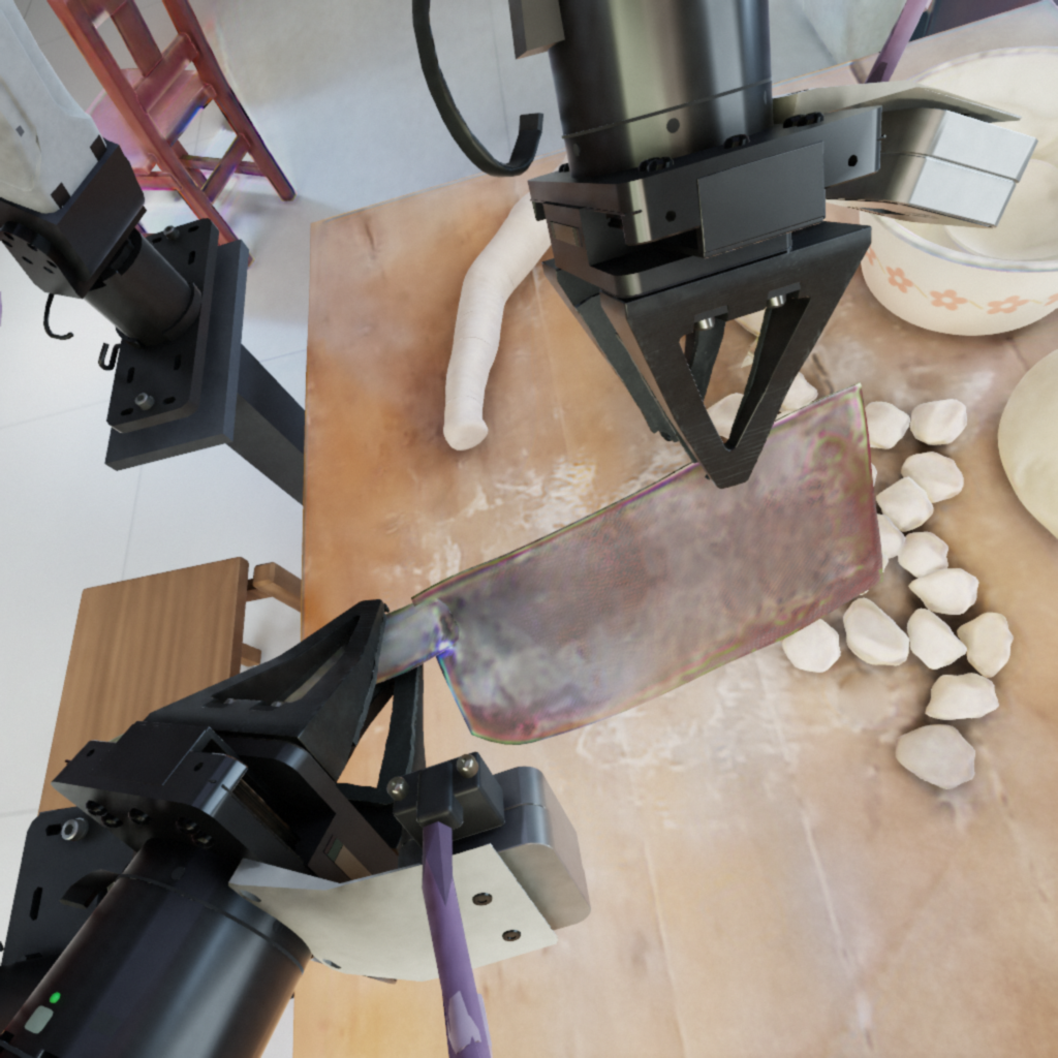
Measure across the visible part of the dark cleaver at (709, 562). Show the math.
Physical size ≈ 19.6 cm
Edge pixels: (449, 688), (873, 484)
Size in the image = √((873 - 449)² + (688 - 484)²) = 471 px
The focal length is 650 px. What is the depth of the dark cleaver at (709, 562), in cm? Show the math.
Distance from the camera = focal length · physical size / size in the image = 650 · 19.6 / 471 = 27.0 cm
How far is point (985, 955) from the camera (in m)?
0.284
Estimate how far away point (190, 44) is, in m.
1.185
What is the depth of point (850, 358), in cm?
41.6
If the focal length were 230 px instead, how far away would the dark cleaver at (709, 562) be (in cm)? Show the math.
Distance from the camera = focal length · physical size / size in the image = 230 · 19.6 / 471 = 9.6 cm
